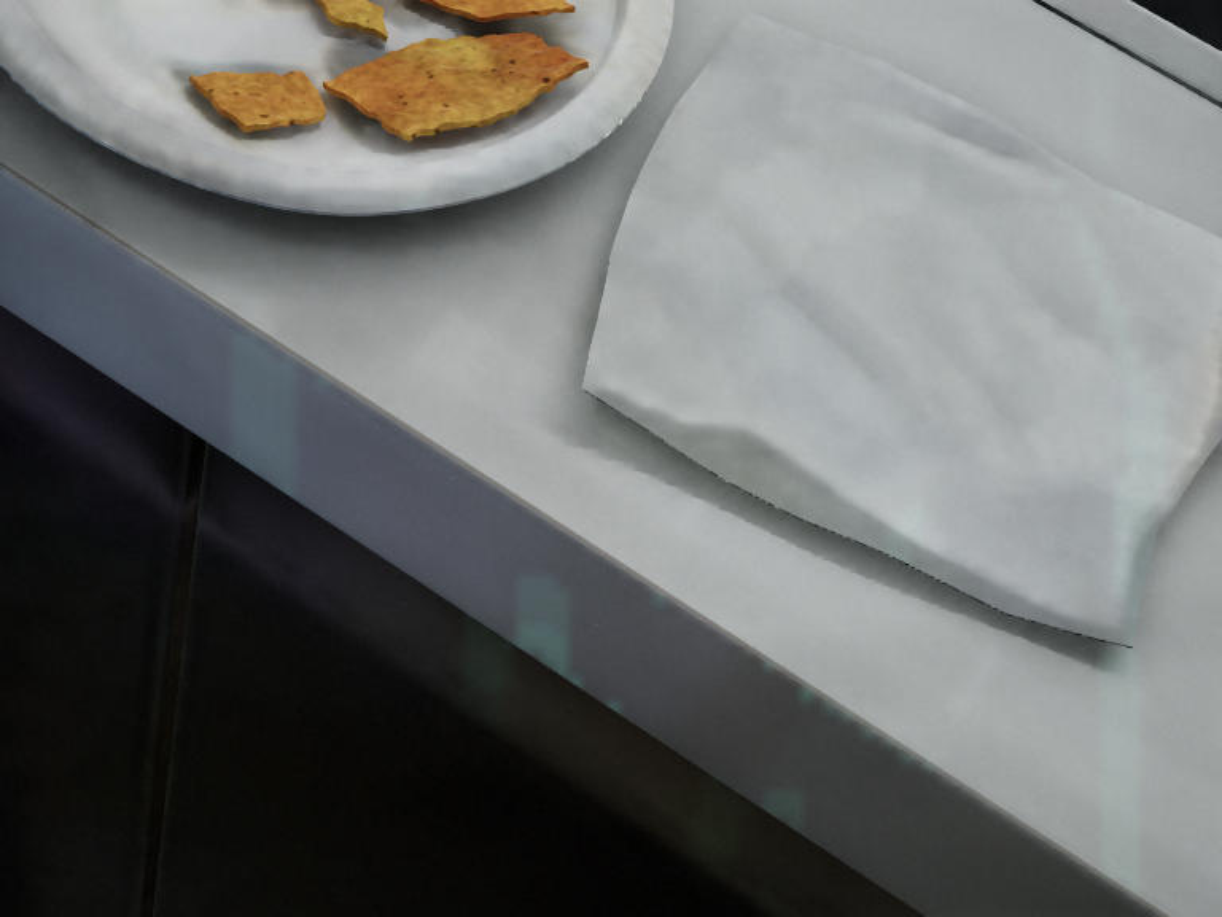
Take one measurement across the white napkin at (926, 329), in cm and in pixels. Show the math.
True span ≈ 12.7 cm
Edge pixels: (630, 194), (1207, 458)
Span in the image = √((1207 − 630)² + (458 − 194)²) = 635 px
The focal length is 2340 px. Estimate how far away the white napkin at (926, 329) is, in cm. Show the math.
Distance from the camera = focal length × true span ÷ span in the image = 2340 × 12.7 ÷ 635 = 46.8 cm
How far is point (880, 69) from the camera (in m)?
0.519
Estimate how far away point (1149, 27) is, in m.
0.552
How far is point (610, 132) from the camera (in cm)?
47.4
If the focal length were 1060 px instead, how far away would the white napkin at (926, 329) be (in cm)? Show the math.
Distance from the camera = focal length × true span ÷ span in the image = 1060 × 12.7 ÷ 635 = 21.2 cm
